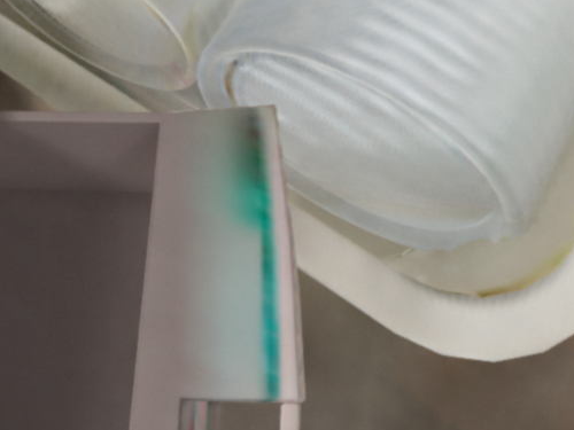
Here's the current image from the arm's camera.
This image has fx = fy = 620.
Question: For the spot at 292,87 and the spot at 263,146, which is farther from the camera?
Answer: spot at 292,87

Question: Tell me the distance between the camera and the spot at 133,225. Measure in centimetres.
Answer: 15.7

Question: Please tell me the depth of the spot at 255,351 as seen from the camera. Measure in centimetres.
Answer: 10.4

